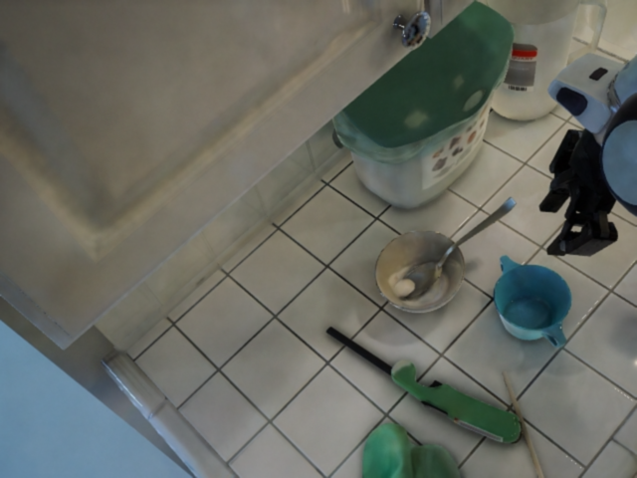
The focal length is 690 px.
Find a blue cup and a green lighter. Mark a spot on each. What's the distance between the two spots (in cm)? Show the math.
Blue cup: pixel (534, 309), depth ≈ 94.8 cm
Green lighter: pixel (456, 409), depth ≈ 87.2 cm
Difference in the image plane ≈ 17.2 cm
Depth difference = 94.8 - 87.2 = 7.6 cm
Straight-line distance = sqrt(difference in the image plane^2 + depth difference^2) = sqrt(17.2^2 + 7.6^2) = 18.8 cm
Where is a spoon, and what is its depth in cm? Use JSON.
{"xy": [424, 280], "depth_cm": 98.8}
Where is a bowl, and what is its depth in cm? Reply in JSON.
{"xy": [391, 266], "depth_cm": 99.4}
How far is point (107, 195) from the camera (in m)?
0.432
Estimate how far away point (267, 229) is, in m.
1.108
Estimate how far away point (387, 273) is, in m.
0.987
